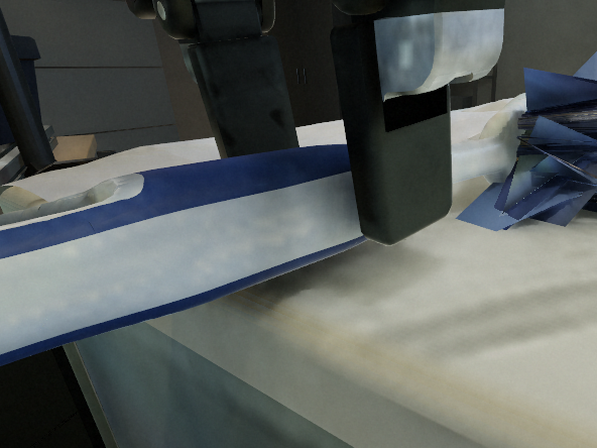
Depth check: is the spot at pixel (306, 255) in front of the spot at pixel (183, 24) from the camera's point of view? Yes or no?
yes
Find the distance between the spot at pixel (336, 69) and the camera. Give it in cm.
Roughly 6.9cm.
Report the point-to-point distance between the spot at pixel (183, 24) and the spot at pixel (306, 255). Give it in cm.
The distance is about 6.4cm.
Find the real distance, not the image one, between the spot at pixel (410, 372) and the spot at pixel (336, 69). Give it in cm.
5.0cm or so.
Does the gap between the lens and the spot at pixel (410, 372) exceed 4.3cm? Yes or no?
yes
